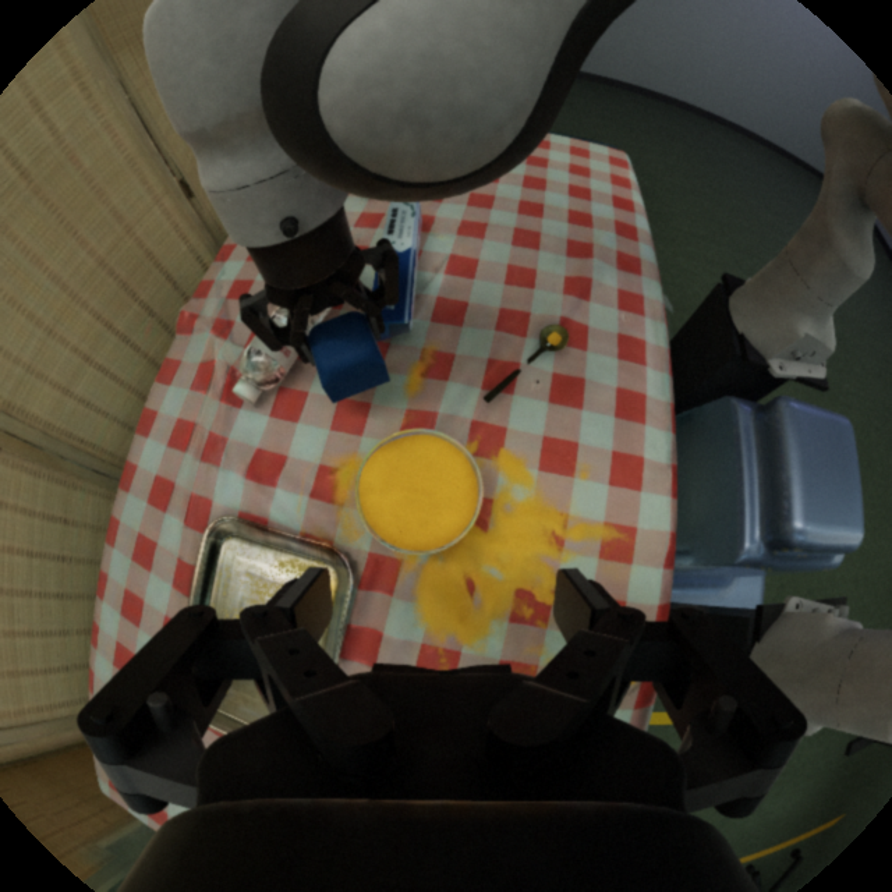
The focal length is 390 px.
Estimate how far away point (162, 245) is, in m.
0.456
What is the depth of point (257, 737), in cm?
4.9
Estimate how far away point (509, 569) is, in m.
0.370
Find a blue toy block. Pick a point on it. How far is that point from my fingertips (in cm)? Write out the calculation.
Where the fingertips would meet: pixel (442, 588), depth ≈ 14.4 cm
Blue toy block: pixel (363, 363), depth ≈ 33.3 cm
Ahead = object depth - fingertip depth = 33.3 - 14.4 = 18.9 cm
Right of the fingertips ≈ -7.2 cm
Down from the fingertips ≈ -12.8 cm
Distance = √(ahead² + right² + down²) = √(18.9² + (-7.2)² + (-12.8)²) = 23.9 cm
